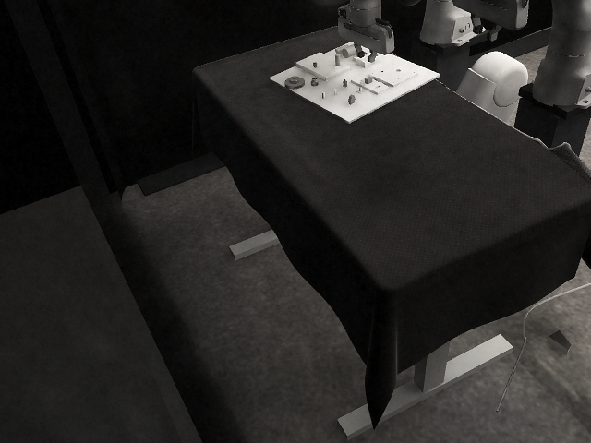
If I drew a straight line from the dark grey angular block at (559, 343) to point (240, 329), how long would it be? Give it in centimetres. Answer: Close to 109 centimetres.
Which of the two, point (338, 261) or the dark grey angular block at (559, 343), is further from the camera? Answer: I'd go with the dark grey angular block at (559, 343).
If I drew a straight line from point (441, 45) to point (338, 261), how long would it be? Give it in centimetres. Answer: roughly 97 centimetres
